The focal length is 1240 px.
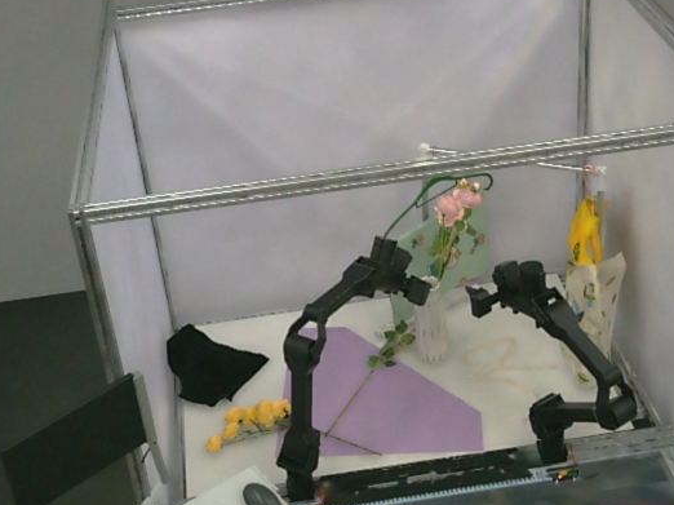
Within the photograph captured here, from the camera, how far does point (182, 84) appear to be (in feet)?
10.557

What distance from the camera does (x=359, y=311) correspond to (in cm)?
355.2

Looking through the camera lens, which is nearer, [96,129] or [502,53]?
[96,129]

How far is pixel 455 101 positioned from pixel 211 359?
963 mm

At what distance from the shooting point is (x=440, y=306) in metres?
3.236

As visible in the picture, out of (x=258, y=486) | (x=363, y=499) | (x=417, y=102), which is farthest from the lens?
(x=417, y=102)

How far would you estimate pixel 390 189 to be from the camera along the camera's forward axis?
346.0 cm

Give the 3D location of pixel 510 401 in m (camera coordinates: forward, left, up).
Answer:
(3.165, -0.445, -0.380)

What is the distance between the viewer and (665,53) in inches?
106.75

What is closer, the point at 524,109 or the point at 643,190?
the point at 643,190

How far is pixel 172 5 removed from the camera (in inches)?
120.73

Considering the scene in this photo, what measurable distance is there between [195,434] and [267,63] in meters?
0.972

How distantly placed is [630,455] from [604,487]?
13.0cm

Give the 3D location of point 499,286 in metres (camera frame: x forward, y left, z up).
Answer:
(2.843, -0.373, -0.077)

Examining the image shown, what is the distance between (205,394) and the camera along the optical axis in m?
3.269

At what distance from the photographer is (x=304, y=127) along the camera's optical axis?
10.910 ft

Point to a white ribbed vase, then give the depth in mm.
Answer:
[431, 351], 3287 mm

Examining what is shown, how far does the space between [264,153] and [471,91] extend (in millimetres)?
585
